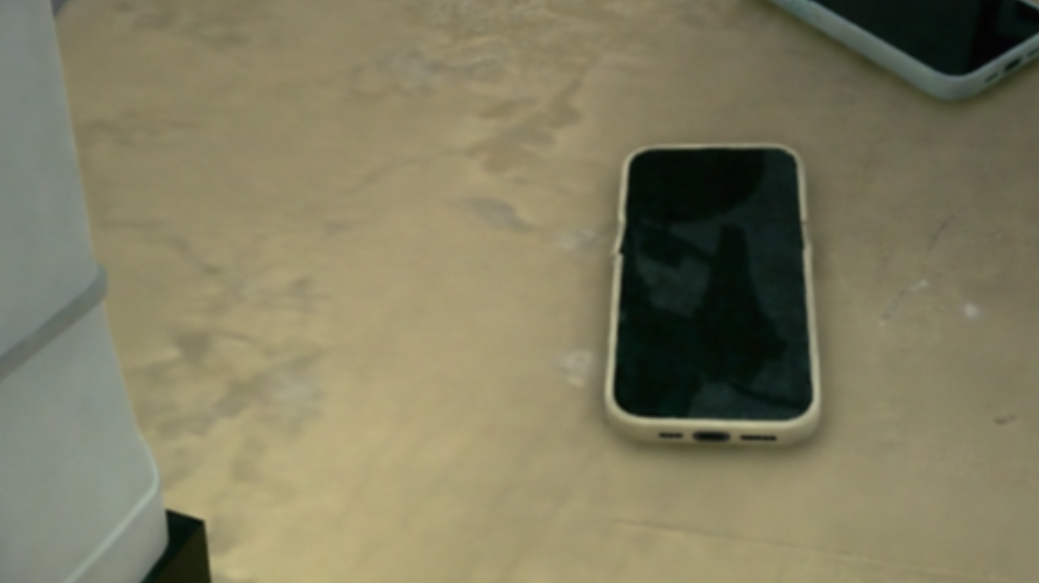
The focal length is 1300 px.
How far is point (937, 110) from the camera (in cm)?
57.8
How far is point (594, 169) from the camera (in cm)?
57.6
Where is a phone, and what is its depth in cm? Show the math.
Position in the image: (694, 228)
Endpoints: (613, 294), (813, 294)
Size in the image = 813 - 613 = 200 px
Real size: about 7.5 cm
Distance from the camera = focal length * real size / size in the image = 1300 * 7.5 / 200 = 48.8 cm
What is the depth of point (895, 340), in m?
0.485
